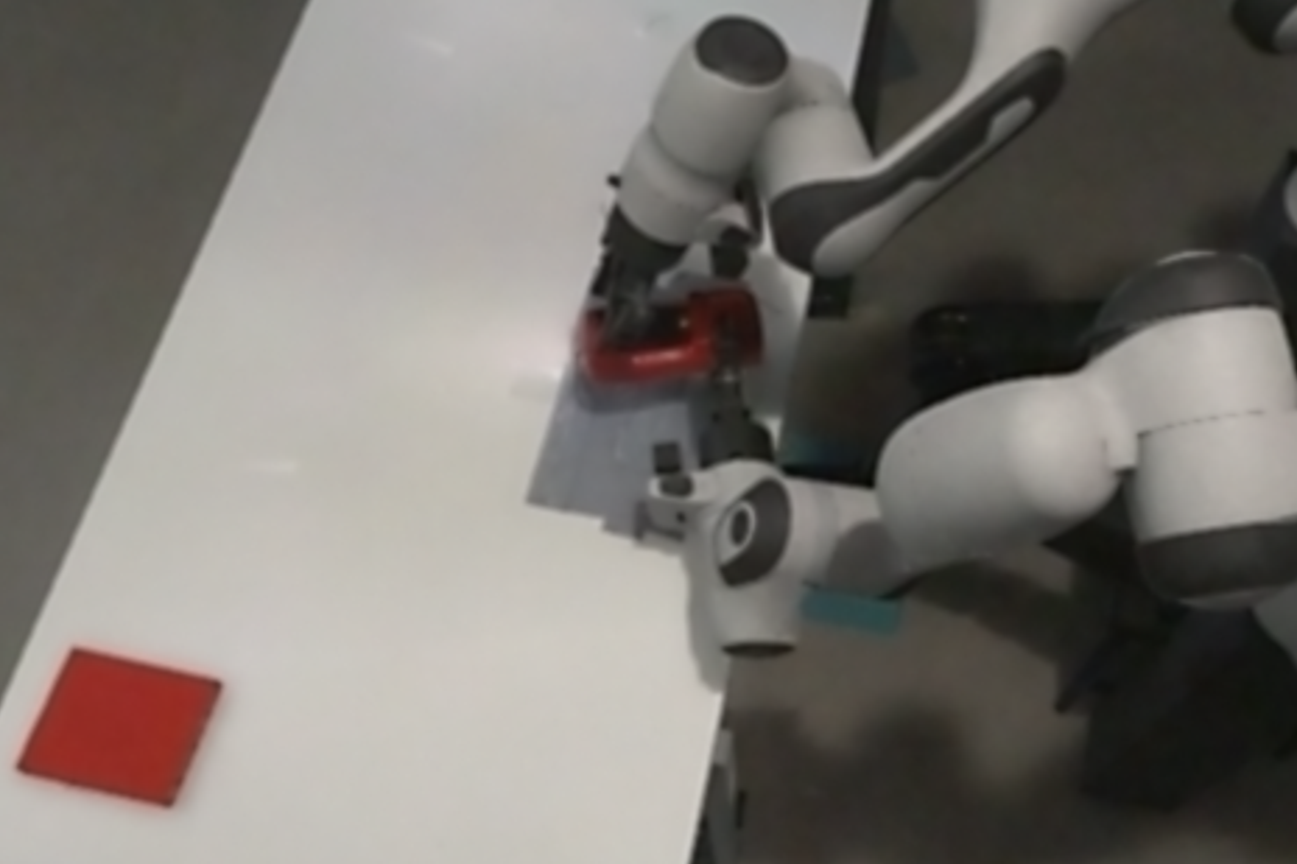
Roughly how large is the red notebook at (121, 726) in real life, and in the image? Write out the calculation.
Physical size ≈ 15.6 cm
Endpoints: (42, 708), (198, 745)
Apparent size = √((198 - 42)² + (745 - 708)²) = 160 px
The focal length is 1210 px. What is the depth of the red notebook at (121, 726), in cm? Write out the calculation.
Depth = focal length × physical size / apparent size = 1210 × 15.6 / 160 = 118.0 cm
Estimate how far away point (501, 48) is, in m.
1.467
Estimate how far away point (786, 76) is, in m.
0.912
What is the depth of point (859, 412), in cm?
206.5
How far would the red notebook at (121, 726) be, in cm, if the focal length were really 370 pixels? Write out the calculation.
Depth = focal length × physical size / apparent size = 370 × 15.6 / 160 = 36.1 cm
